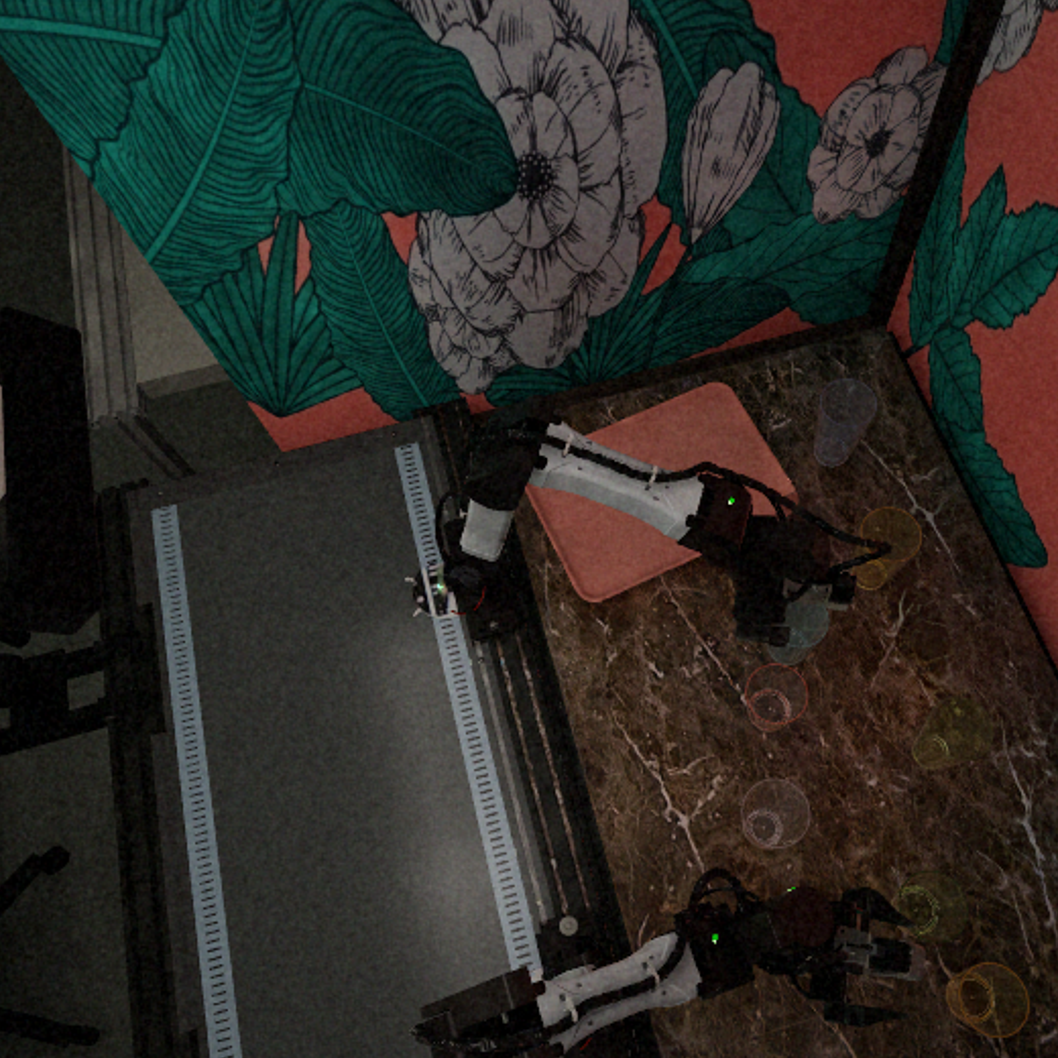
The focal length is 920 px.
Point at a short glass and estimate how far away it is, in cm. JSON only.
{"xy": [782, 692], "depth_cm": 131.0}
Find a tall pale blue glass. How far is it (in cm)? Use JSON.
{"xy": [839, 420], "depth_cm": 143.4}
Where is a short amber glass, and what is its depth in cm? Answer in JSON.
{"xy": [987, 1002], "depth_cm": 115.9}
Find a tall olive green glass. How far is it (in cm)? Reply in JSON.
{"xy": [967, 727], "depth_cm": 121.8}
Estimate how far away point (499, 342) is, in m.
1.418
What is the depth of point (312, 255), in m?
1.165
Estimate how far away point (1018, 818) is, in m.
1.253
